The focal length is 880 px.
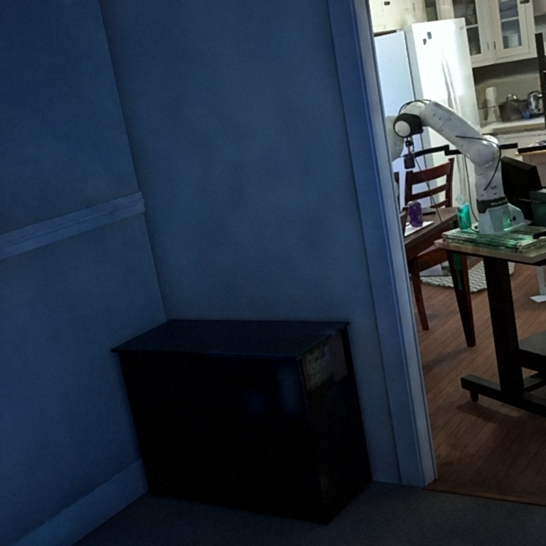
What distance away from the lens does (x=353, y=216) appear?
10.475 ft

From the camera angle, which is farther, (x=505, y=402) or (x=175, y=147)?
(x=505, y=402)

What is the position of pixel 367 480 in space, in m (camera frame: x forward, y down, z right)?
(3.441, 0.811, 0.369)

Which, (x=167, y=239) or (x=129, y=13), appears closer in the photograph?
(x=129, y=13)

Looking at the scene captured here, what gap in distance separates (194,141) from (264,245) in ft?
1.65

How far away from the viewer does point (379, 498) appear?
10.893 feet

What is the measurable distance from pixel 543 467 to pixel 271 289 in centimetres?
124.5

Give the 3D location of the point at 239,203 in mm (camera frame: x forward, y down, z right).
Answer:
(3464, -273, -130)

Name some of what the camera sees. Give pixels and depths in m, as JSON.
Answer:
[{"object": "chair", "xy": [427, 173], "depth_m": 5.015}, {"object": "low cabinet", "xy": [229, 384], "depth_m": 3.271}]

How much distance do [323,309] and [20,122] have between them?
1331mm

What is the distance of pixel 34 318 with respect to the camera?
3278 millimetres

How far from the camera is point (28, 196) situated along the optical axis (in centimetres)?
326.3

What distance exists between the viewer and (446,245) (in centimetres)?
382.3

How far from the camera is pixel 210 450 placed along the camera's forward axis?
342.8 cm

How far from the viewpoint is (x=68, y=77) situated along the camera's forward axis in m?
3.43

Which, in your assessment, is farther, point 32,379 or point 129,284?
point 129,284

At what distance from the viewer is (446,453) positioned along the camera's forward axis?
3.60 meters

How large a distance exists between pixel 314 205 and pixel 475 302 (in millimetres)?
2590
